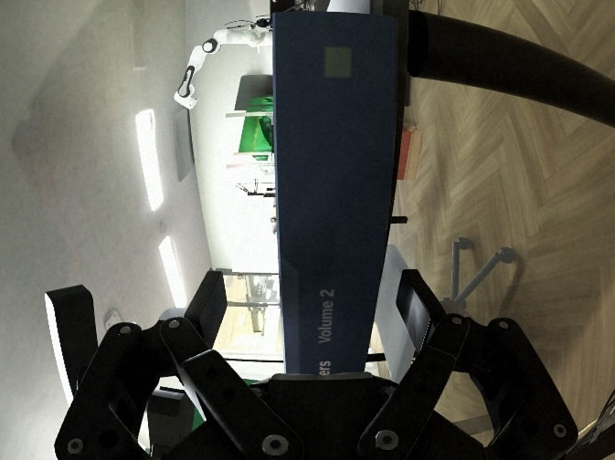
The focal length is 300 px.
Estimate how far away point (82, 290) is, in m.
0.216
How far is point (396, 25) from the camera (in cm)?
8.0
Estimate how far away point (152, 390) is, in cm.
9.2
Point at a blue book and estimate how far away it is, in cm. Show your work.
Pixel: (320, 151)
Edge pixels: (275, 193), (391, 193)
Span in pixels = 391 − 275 = 116 px
True span ≈ 4.1 cm
Distance = focal length × true span / span in pixels = 300 × 4.1 / 116 = 10.6 cm
